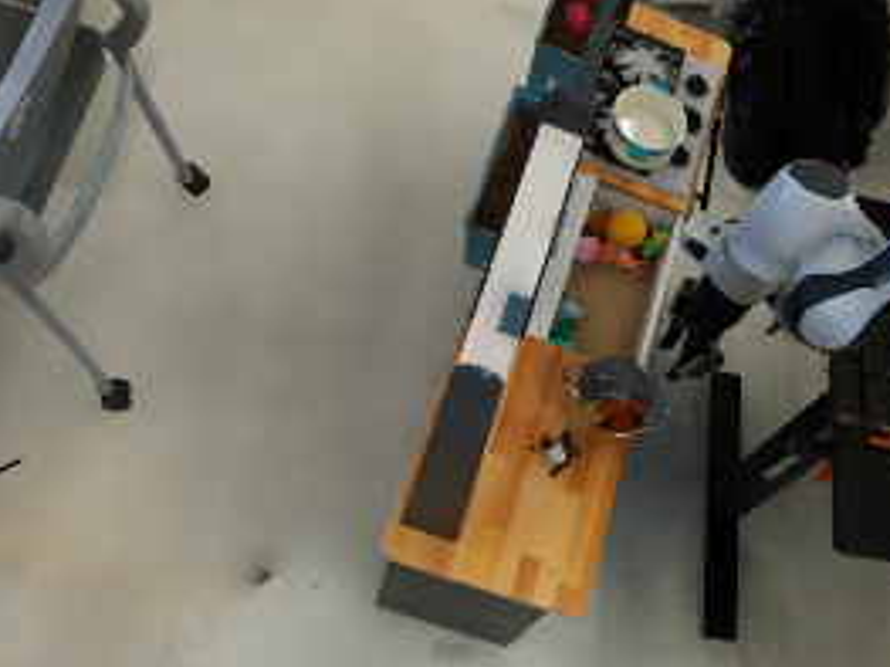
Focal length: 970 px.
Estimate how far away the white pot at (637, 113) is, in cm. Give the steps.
Physical size ≈ 13.4 cm
Opposite edges: (626, 88), (663, 161)
Size in the image = √((663 − 626)² + (161 − 88)²) = 82 px
Depth = focal length × physical size ÷ size in the image = 970 × 13.4 ÷ 82 = 158.5 cm
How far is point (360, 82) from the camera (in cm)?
225.3
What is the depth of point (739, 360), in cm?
225.7
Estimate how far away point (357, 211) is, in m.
2.145
